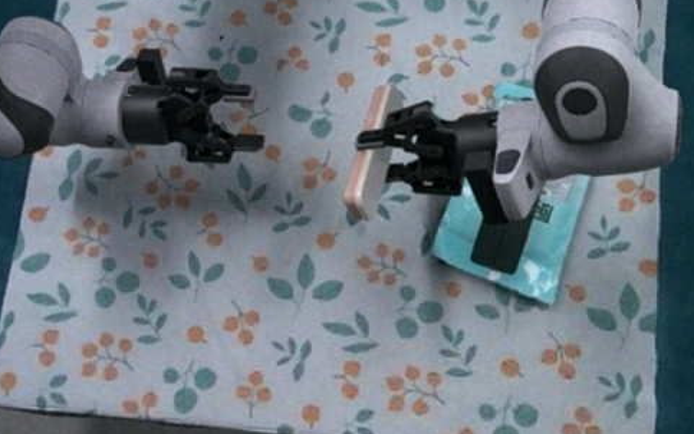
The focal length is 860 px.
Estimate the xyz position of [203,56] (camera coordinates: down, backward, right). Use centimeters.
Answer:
(-24.0, -126.8, -21.6)

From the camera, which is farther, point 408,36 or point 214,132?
point 408,36

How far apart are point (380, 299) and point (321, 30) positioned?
40.6 centimetres

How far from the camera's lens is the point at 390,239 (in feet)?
3.885

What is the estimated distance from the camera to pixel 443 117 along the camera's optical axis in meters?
1.211

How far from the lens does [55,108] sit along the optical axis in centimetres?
96.9

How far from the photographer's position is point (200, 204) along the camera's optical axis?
1222 mm

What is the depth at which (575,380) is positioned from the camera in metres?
1.123

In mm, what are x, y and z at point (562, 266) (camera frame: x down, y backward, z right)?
(66, -1153, 286)

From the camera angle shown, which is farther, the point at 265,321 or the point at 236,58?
the point at 236,58

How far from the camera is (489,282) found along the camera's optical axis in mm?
1159

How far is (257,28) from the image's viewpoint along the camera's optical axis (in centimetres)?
126.8

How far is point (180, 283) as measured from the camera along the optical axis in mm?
1202

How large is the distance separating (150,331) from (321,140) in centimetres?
36.2

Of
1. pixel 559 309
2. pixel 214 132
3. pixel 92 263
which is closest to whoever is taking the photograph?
pixel 214 132

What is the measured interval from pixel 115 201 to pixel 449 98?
0.505 metres

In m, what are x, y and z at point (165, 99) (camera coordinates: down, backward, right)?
(-0.142, -1.027, -0.220)

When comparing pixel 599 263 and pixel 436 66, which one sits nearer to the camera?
pixel 599 263

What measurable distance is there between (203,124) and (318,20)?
0.307 m

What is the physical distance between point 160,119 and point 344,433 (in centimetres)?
47.4

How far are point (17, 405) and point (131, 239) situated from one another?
0.280 m

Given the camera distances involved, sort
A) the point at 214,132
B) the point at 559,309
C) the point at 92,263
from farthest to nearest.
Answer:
the point at 92,263
the point at 559,309
the point at 214,132

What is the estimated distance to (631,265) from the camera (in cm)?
114.4
